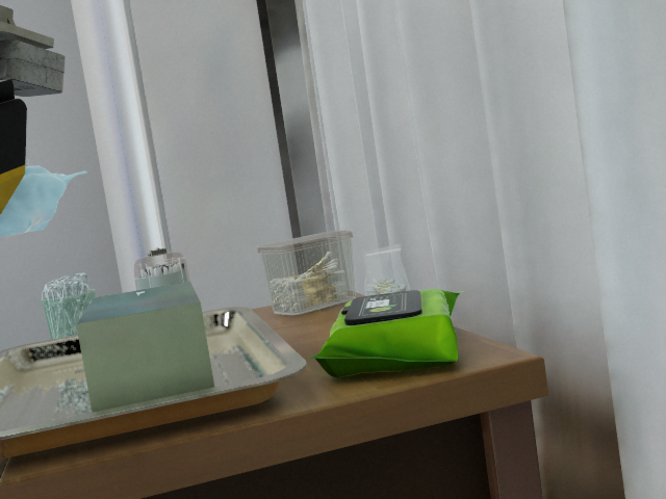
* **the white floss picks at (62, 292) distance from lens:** 85.0 centimeters
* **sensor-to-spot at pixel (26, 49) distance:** 44.5 centimeters
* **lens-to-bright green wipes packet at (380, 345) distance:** 56.5 centimeters
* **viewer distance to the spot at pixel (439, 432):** 56.3 centimeters
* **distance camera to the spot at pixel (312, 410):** 51.0 centimeters
